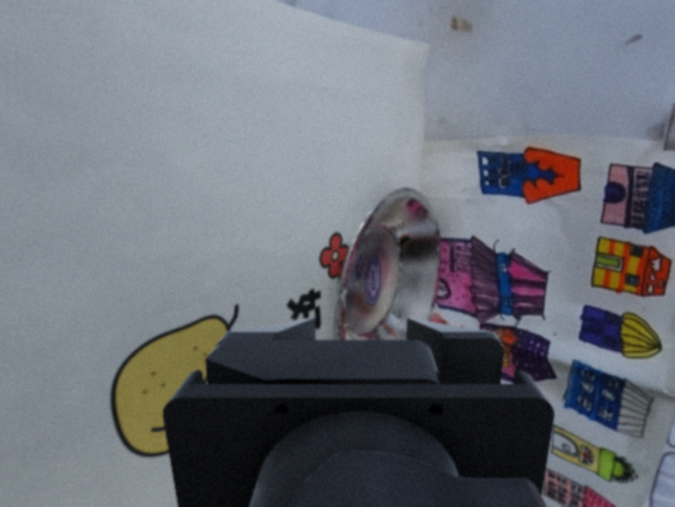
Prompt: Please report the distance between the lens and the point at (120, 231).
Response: 6.2 inches

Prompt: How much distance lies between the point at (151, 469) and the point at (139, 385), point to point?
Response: 1.7 inches

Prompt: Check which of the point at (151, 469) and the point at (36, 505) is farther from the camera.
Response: The point at (151, 469)

